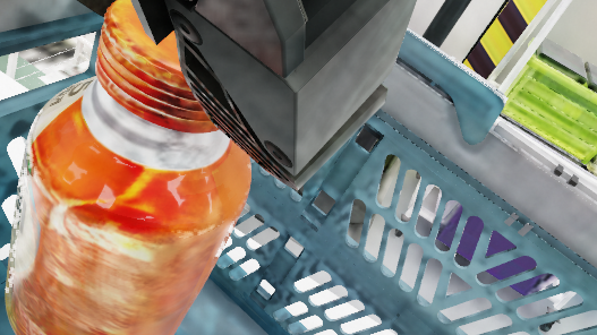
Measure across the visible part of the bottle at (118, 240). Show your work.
Physical size ≈ 5.9 cm
Edge pixels: (15, 196), (207, 279)
Size in pixels = √((207 - 15)² + (279 - 196)²) = 209 px
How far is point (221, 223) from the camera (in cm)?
14.5
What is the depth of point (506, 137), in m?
0.252
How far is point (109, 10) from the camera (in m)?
0.124
